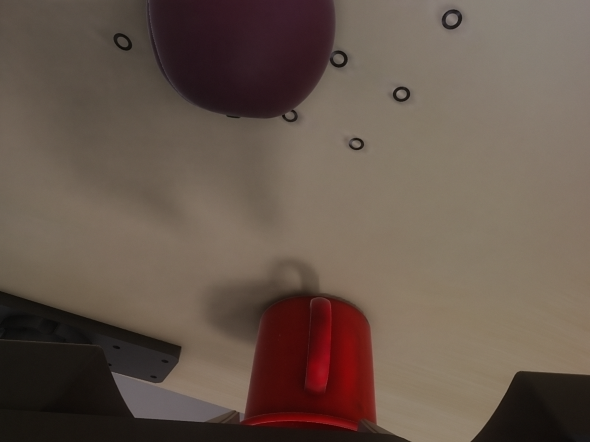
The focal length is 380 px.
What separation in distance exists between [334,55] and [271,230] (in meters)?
0.10

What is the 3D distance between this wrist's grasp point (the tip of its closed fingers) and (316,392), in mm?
55

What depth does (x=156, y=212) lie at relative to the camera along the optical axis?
20.7 centimetres

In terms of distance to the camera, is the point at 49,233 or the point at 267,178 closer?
the point at 267,178

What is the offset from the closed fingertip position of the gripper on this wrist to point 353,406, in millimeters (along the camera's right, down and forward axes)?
(30, 20, 57)

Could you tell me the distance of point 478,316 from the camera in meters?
0.25

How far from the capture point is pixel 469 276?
0.734 ft

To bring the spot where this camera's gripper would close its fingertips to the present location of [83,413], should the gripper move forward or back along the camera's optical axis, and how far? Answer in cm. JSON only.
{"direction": "back", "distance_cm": 10.0}

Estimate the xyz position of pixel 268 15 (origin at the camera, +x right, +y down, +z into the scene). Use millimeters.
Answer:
(-6, -47, 88)

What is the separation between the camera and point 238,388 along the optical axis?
375 millimetres

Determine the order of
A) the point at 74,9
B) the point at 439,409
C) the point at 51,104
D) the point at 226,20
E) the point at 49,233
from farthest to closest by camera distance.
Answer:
the point at 439,409, the point at 49,233, the point at 51,104, the point at 74,9, the point at 226,20

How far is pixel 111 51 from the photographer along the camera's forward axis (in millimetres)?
146

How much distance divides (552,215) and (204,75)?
0.18 m

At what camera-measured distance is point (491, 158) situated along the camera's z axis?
0.542ft

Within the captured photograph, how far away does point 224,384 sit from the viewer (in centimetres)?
37.1

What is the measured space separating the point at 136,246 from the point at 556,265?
0.785 feet

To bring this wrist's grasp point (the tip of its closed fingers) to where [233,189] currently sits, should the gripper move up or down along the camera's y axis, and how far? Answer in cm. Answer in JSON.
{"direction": "up", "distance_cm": 9.4}

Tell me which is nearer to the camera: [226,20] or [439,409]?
[226,20]

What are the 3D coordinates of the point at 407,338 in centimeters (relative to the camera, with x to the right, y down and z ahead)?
(8.2, 8.6, 27.9)

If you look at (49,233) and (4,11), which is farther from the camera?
(49,233)

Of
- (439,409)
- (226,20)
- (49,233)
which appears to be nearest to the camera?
(226,20)

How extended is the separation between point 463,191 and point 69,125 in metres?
0.18

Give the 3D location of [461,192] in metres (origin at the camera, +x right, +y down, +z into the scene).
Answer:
(0.078, -0.014, 0.180)

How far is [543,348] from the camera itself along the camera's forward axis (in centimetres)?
27.4

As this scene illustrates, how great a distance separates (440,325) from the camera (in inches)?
10.37

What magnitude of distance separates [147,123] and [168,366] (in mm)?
235

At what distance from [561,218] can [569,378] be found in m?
0.17
